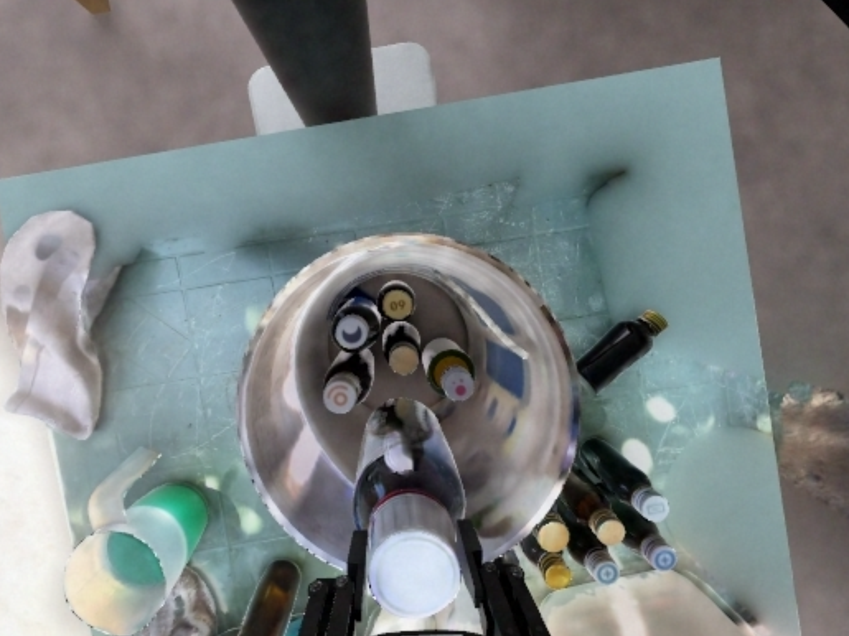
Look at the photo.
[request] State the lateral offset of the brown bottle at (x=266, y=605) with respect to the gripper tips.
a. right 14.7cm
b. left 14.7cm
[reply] b
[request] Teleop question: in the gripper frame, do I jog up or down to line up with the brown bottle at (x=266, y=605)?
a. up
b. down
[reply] b
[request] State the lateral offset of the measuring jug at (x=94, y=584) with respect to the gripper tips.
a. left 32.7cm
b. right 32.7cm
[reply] a
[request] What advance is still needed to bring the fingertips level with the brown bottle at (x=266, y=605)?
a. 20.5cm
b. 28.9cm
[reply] a
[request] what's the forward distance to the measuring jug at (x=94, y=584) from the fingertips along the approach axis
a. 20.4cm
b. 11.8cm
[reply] a
